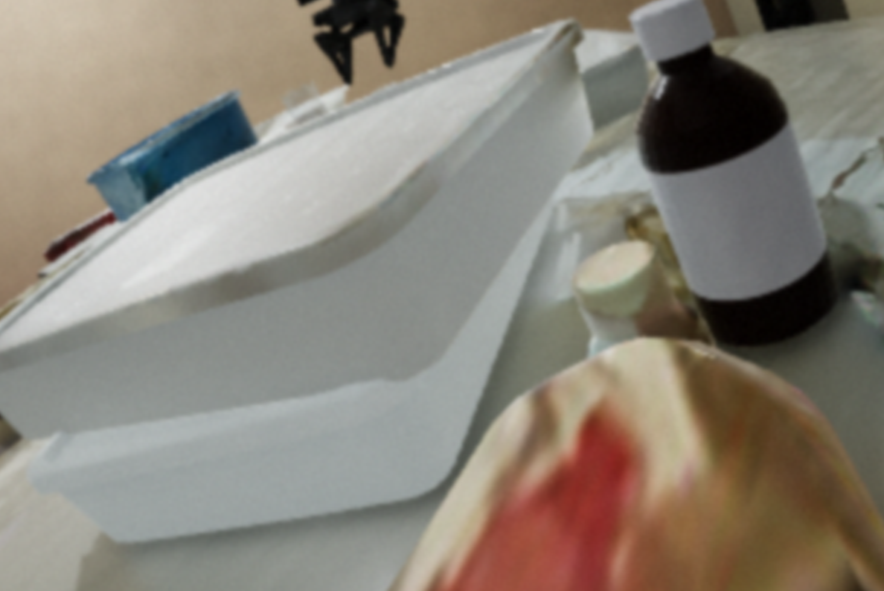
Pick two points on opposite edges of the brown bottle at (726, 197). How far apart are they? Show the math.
Real span ~ 6.3 cm
Endpoints: (663, 222), (805, 167)
Span in the image = sqrt((805 - 663)**2 + (222 - 167)**2) = 152 px
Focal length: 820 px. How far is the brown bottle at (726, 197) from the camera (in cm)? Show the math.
Depth = focal length * real span / span in the image = 820 * 6.3 / 152 = 34.0 cm
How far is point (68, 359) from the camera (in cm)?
37.5
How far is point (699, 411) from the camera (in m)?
0.190
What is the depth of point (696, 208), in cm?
31.8
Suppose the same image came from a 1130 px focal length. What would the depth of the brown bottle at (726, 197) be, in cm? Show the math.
Depth = focal length * real span / span in the image = 1130 * 6.3 / 152 = 46.8 cm
